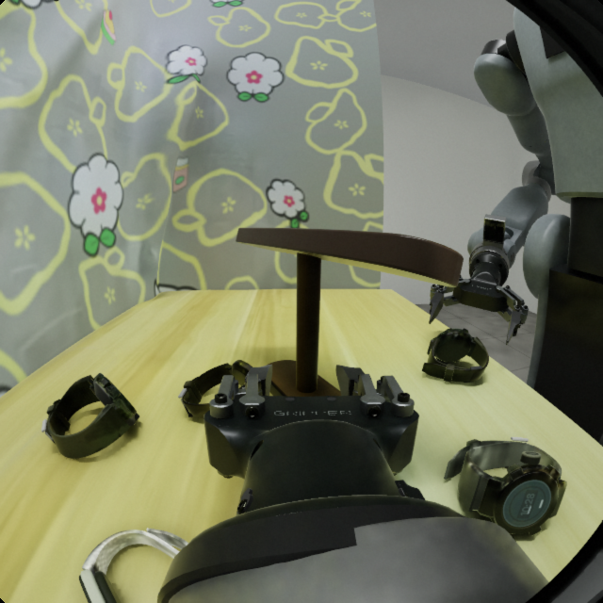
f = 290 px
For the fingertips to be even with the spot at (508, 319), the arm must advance 9.9 cm.
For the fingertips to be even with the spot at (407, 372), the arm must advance 7.2 cm.
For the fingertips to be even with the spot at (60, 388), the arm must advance 0.6 cm.
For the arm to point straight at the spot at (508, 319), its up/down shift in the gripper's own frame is 2.0 cm up.
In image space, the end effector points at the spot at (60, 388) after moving down.
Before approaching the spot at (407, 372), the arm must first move 11.9 cm right and 3.3 cm down.
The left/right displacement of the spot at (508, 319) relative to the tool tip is 28.8 cm right.
